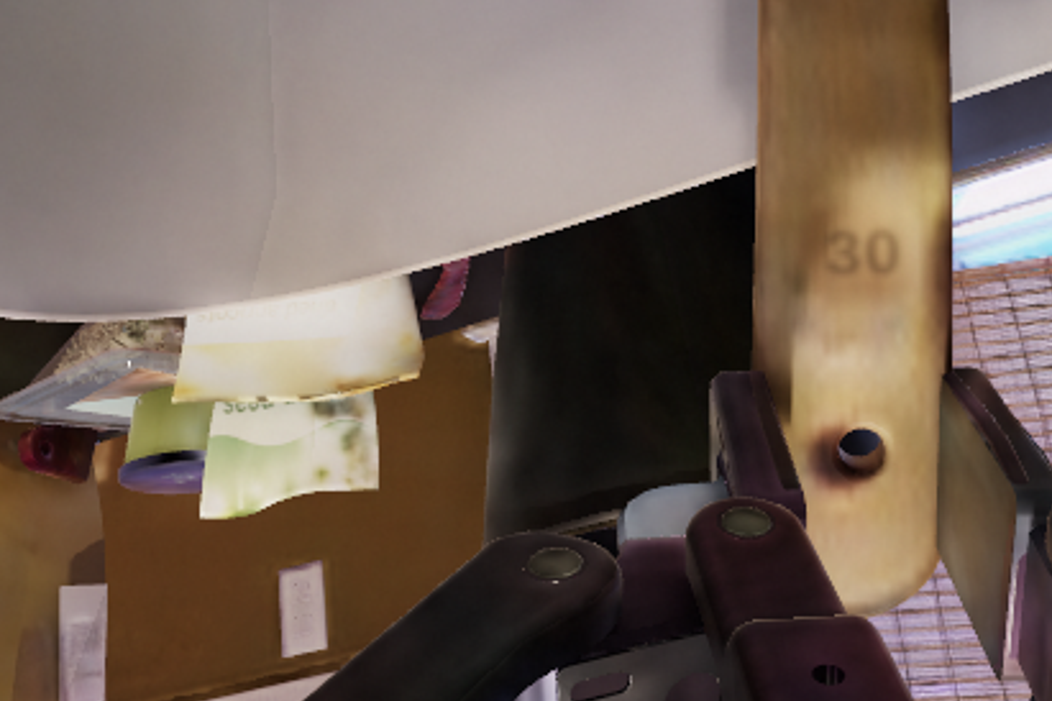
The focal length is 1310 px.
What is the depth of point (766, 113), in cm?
16.1
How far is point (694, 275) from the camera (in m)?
0.752
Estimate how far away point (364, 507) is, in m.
1.803
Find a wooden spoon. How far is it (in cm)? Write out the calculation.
Location: (817, 282)
Edge pixels: (757, 62), (949, 62)
Apparent size = 949 - 757 = 192 px
Actual size ≈ 2.3 cm
Depth = focal length * actual size / apparent size = 1310 * 2.3 / 192 = 15.7 cm
